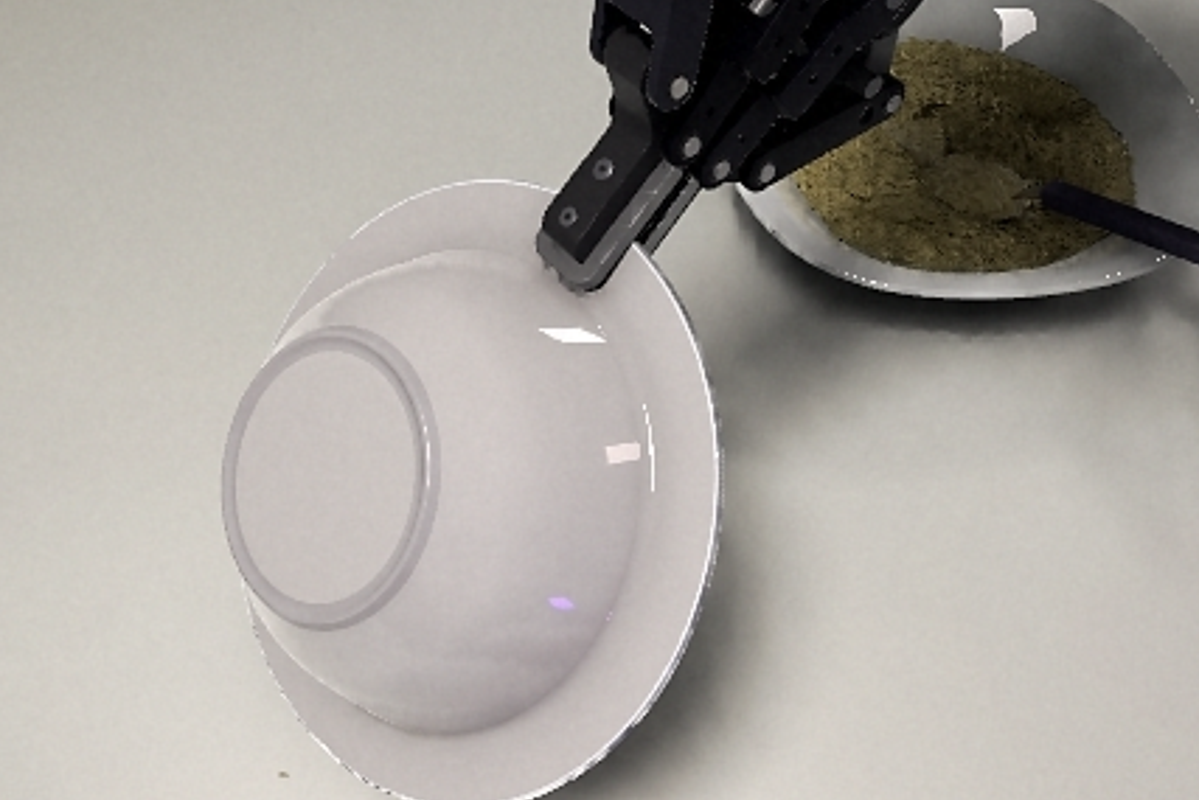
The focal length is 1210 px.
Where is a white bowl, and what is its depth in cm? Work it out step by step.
Location: (400, 596)
Opposite edges: (267, 355), (690, 637)
Apparent size = sqrt((690 - 267)**2 + (637 - 355)**2) = 508 px
Physical size ~ 12.4 cm
Depth = focal length * physical size / apparent size = 1210 * 12.4 / 508 = 29.5 cm
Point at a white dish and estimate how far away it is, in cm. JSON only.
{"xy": [1003, 4], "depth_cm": 57.9}
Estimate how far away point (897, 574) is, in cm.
44.1
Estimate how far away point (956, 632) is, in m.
0.43
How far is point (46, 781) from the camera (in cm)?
38.5
